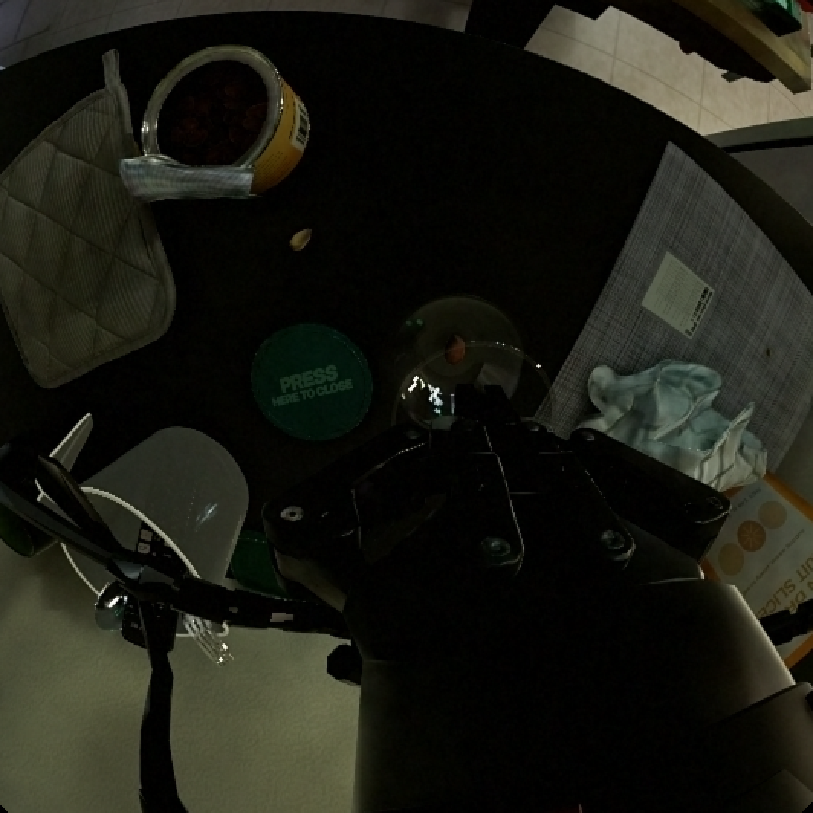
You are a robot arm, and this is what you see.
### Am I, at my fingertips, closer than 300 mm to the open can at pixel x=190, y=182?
yes

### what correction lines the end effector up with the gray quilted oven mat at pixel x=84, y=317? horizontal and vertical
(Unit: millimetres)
280 mm left; 34 mm up

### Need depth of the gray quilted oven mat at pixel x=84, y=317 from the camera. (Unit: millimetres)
234 mm

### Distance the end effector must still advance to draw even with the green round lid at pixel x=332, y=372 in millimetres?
91 mm

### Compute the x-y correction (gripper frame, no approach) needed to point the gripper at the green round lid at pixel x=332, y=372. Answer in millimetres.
81 mm left; 19 mm down

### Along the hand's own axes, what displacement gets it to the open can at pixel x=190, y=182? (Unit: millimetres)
134 mm left; 105 mm up; 23 mm forward

